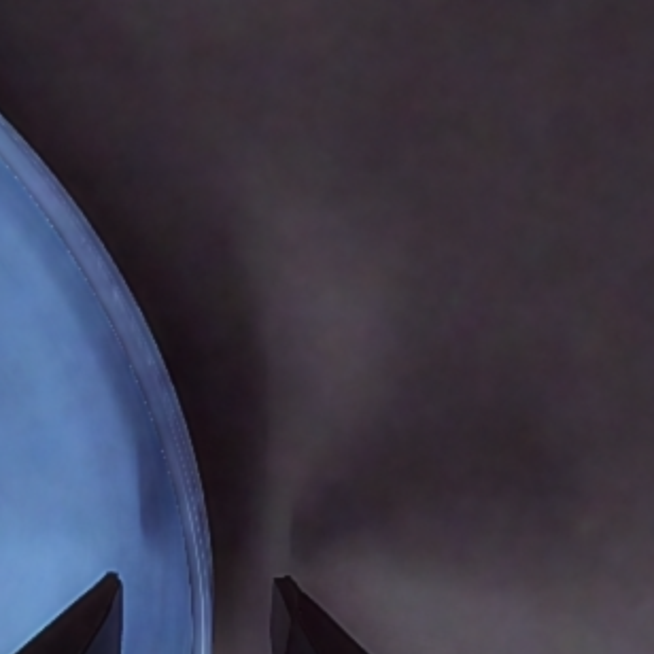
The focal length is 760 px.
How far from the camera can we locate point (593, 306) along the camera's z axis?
0.369 ft

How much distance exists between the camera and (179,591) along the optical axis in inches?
4.84

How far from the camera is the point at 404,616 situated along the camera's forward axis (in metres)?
0.13

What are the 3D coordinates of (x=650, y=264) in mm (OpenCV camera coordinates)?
(40, -7, 110)

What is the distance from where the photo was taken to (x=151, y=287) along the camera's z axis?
125 mm

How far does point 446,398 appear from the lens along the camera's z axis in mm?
119

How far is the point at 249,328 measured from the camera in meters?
0.12

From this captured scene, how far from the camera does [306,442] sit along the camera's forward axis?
0.412 ft

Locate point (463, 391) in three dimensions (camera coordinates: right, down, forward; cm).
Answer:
(1.9, 1.0, 11.9)

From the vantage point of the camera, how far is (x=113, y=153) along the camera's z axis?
0.12 metres

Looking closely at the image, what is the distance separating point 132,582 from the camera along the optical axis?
13.2 centimetres
